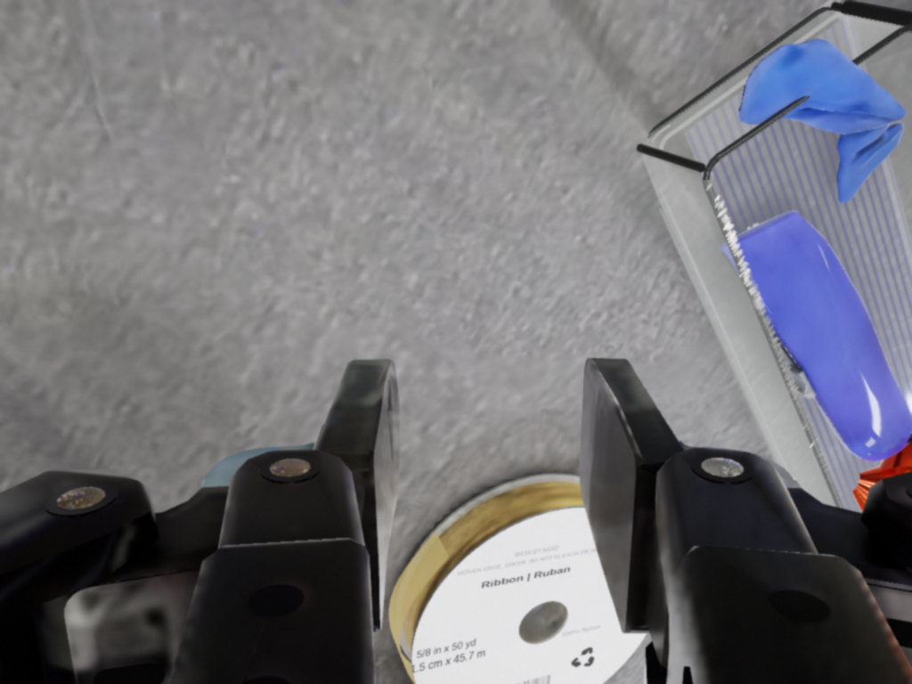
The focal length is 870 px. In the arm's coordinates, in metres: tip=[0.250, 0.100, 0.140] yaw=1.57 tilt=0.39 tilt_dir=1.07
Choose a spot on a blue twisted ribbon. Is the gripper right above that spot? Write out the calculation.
Blue twisted ribbon: pixel (851, 97)
Where the gripper would land: (319, 191)
Error right in the picture ≈ 0.140 m
Error up in the picture ≈ 0.022 m
Picture right, in the arm's axes = (cos(yaw), sin(yaw)) = (cos(1.57), sin(1.57)) = (0.001, 1.000)
Picture up, in the arm's axes = (-sin(yaw), cos(yaw)) = (-1.000, 0.001)
Move = error right × picture right + error up × picture up = 0.140 × (0.001, 1.000) + 0.022 × (-1.000, 0.001) = (-0.022, 0.140) m
New position = tip + move = (0.250, 0.100) + (-0.022, 0.140) = (0.228, 0.240) m
Distance to move = √((-0.022)² + 0.140²) = 0.142 m
Lined up (within 0.02 m)? 0.142 ≥ 0.02, so no
